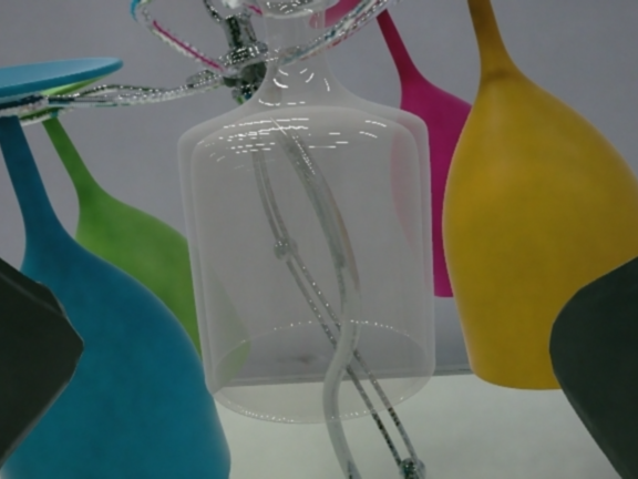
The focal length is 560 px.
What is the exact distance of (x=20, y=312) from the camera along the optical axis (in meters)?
0.08

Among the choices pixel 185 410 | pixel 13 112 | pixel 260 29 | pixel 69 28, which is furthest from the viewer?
pixel 69 28

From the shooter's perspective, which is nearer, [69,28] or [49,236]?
[49,236]

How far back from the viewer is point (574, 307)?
0.288 ft

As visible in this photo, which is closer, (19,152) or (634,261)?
(634,261)

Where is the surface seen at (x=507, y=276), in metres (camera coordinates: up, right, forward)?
(-0.013, 0.066, 0.191)

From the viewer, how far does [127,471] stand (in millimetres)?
188

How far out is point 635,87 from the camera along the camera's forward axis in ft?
1.43

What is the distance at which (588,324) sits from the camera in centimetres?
8.3

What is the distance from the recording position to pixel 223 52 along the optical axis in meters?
0.53

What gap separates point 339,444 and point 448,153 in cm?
18.3

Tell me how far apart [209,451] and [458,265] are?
4.73 inches

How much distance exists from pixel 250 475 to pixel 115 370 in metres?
0.35

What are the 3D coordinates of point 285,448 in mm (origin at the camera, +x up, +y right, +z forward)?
(-192, -31, 513)

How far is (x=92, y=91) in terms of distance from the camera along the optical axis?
0.30m

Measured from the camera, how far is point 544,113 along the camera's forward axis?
0.20 metres

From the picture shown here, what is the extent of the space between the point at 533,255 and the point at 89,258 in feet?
0.50
